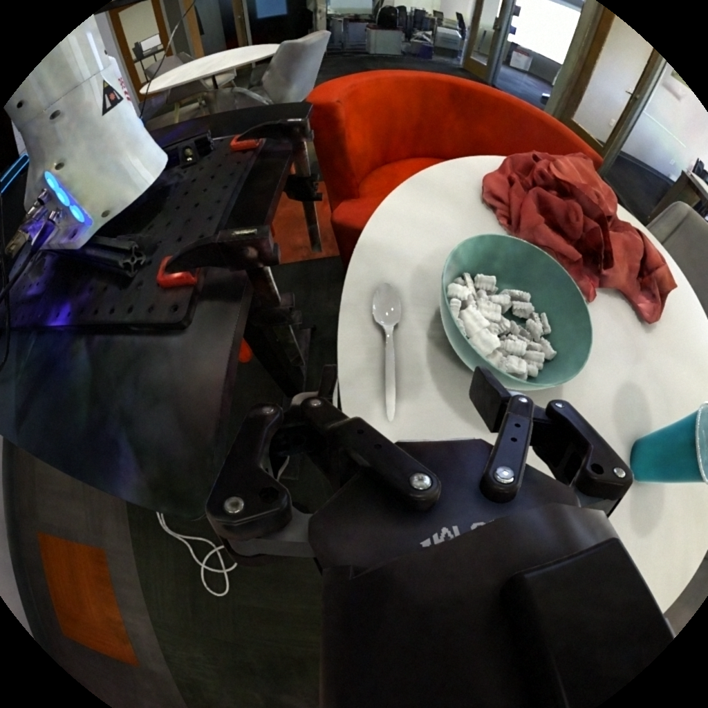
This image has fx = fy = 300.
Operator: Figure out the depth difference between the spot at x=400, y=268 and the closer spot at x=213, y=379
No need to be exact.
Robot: My estimate is 14 cm.
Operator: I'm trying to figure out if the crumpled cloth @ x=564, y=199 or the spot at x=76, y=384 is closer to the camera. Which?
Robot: Going with the spot at x=76, y=384.
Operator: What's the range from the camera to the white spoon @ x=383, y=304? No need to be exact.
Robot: Approximately 31 cm.
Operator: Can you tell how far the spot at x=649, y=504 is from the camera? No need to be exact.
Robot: 21 cm or so.
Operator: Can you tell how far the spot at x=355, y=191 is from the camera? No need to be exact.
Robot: Approximately 83 cm.
